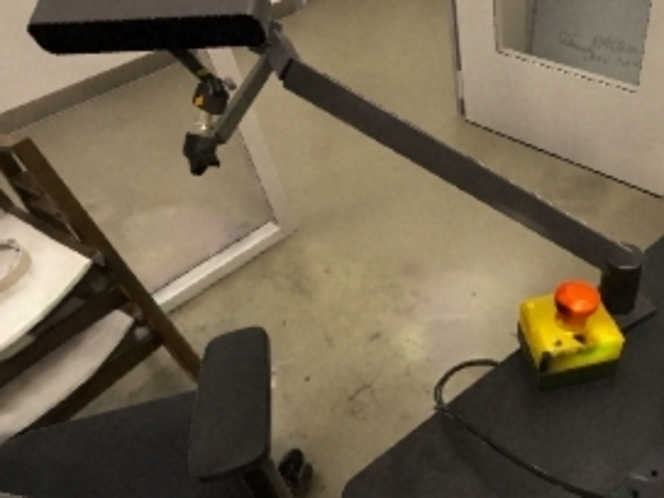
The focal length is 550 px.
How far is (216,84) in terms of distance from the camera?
0.511 metres

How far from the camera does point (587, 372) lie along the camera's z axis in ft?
1.512

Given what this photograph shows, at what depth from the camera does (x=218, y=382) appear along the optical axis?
2.575 feet

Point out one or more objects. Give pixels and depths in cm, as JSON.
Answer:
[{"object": "stop button", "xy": [570, 316], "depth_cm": 43.6}]

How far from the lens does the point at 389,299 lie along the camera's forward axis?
1.684m

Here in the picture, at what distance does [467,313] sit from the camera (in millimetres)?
1558

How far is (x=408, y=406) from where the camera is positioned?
1.384 metres

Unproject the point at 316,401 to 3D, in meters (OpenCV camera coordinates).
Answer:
(-0.013, 0.413, 1.478)

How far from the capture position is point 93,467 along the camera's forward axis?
953 millimetres

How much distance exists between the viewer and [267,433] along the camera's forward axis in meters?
0.704

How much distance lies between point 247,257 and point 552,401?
158.0 centimetres

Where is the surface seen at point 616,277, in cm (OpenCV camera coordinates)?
(27.2, 2.8, 47.0)
